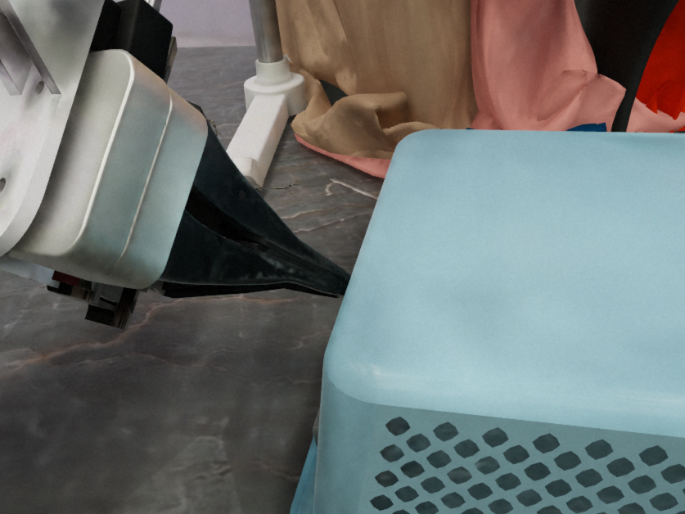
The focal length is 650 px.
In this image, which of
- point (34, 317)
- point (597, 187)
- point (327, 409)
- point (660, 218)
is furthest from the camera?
point (34, 317)

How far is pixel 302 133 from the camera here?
1.774 feet

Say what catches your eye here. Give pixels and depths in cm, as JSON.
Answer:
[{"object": "clothes rack", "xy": [257, 128], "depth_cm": 52.9}, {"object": "light blue plastic basket", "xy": [640, 304], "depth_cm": 20.1}]

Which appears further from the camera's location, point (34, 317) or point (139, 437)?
point (34, 317)

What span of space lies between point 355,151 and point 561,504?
0.348m

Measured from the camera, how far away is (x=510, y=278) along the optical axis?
216mm

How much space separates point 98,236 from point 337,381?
9.0 cm

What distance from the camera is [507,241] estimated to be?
236 mm

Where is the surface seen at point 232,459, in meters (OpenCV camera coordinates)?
(-0.047, 0.086, 0.270)

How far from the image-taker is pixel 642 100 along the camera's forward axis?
0.482m

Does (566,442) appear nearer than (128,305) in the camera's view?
Yes

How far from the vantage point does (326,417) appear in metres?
0.200

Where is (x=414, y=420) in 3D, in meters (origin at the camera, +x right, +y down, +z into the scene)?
(0.020, 0.047, 0.183)

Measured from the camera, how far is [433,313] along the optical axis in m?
0.203

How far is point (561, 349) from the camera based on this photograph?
18.5 cm

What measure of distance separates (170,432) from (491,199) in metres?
0.171

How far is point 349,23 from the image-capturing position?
1.598 ft

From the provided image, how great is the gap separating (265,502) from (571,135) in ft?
0.710
